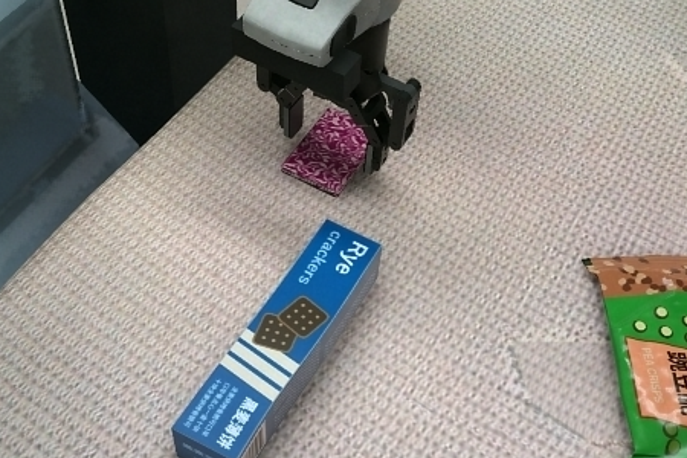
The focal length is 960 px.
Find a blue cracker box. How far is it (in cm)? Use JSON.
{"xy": [257, 382], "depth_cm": 65.5}
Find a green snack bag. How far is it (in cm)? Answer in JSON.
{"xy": [661, 301], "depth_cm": 76.8}
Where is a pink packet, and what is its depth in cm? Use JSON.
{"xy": [322, 161], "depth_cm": 83.4}
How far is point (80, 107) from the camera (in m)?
1.05
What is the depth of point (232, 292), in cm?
74.9
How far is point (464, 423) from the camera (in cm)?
70.9
